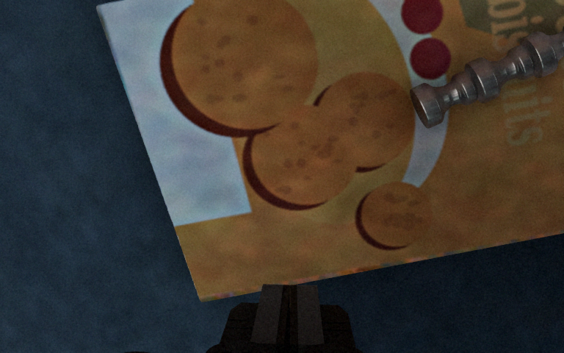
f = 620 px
The spot at [372, 232] is less than 110 mm from camera, true? Reply YES or NO.
Answer:
NO
Length of the straight line joining the spot at [372, 232] and the spot at [319, 123]?
Answer:
Around 36 mm
Tell me the distance from the camera to the spot at [320, 274].
Answer:
Around 187 mm
Quick sanity check: the spot at [319, 123] more than 300 mm out from the camera? Reply YES or NO.
Answer:
NO
How far is the spot at [224, 217] from me, looking through this camera?
Answer:
Around 182 mm
How far away does the spot at [329, 12] sit from the point where this was shot?
Answer:
Around 170 mm
